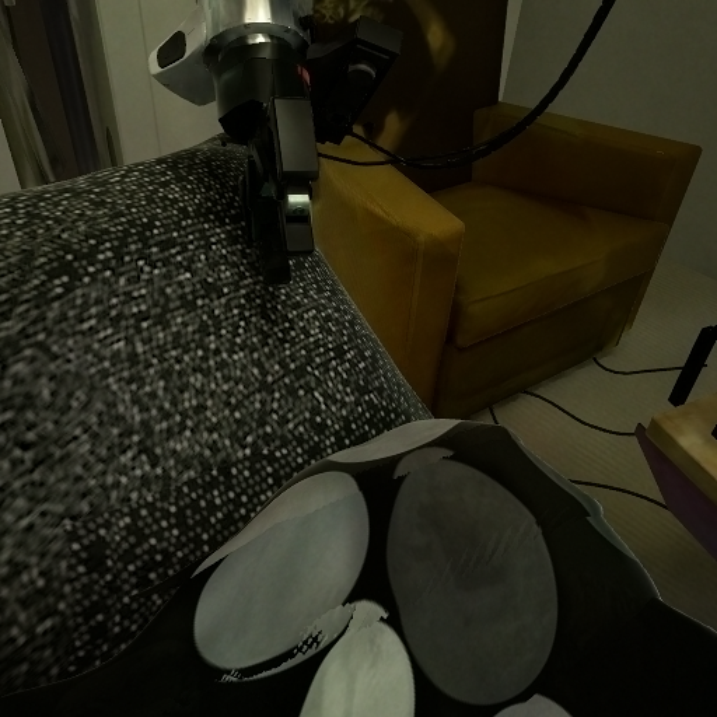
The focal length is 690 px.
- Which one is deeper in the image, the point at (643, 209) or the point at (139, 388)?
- The point at (643, 209)
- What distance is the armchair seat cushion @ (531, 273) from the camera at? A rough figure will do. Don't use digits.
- One hundred fifty-one centimetres
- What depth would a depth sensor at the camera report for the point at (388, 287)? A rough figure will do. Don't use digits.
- One hundred forty-four centimetres
